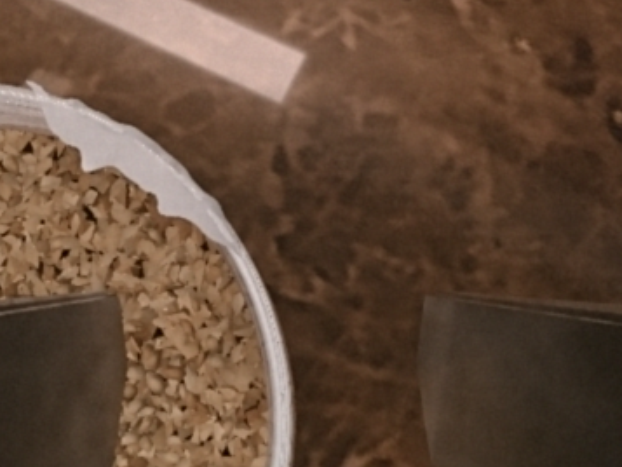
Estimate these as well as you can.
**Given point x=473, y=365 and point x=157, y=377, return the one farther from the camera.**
Point x=157, y=377.

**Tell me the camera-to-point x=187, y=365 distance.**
It's roughly 13.8 cm from the lens.

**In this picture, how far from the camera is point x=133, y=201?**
The depth is 14.2 cm.

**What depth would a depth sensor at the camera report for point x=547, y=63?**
That's 22.1 cm.

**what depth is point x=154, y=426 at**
Point x=154, y=426 sits about 13.8 cm away.

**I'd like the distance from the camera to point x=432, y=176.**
About 21.5 cm from the camera.

